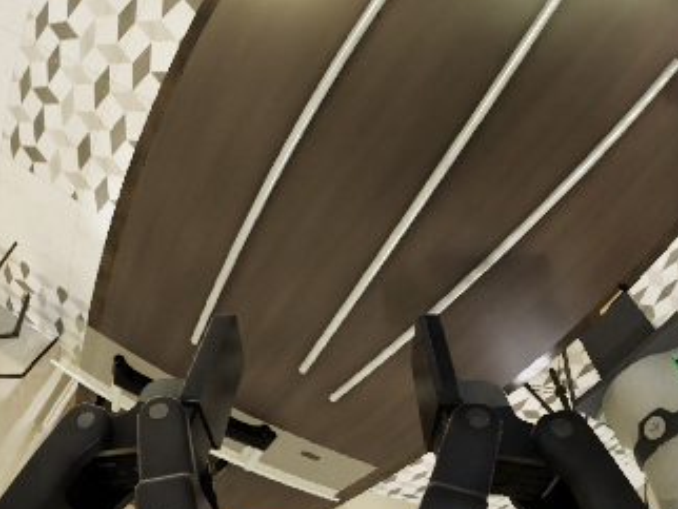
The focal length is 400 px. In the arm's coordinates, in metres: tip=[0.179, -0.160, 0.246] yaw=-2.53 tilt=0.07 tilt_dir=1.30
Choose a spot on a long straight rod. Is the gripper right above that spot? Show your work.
Long straight rod: pixel (584, 167)
Spot straight below the gripper: (358, 140)
Offset right in the image: about 0.230 m
Offset up in the image: about -0.008 m
Image right, in the arm's axes = (cos(yaw), sin(yaw)) = (cos(-2.53), sin(-2.53)) = (-0.819, -0.574)
Image up, in the arm's axes = (-sin(yaw), cos(yaw)) = (0.574, -0.819)
Move = offset right * image right + offset up * image up = 0.230 * (-0.819, -0.574) + (-0.008) * (0.574, -0.819) = (-0.193, -0.125) m
Goal = tip + move = (0.179, -0.160) + (-0.193, -0.125) = (-0.014, -0.285) m
Length of the move = sqrt((-0.193)^2 + (-0.125)^2) = 0.230 m
Lined up (within 0.02 m)? 0.230 >= 0.02, so no
